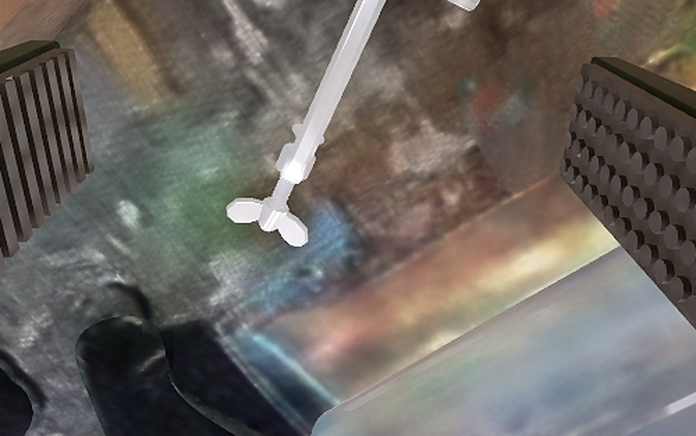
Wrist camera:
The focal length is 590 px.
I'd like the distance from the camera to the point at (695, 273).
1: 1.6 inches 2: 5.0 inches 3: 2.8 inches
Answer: 3: 2.8 inches
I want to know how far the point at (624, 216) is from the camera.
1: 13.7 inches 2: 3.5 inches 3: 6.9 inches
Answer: 2: 3.5 inches
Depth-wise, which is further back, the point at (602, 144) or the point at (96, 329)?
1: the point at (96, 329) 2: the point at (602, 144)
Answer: 1: the point at (96, 329)
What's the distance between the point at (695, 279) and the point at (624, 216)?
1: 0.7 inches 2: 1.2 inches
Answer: 1: 0.7 inches
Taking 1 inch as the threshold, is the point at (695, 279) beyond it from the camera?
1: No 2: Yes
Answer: 2: Yes
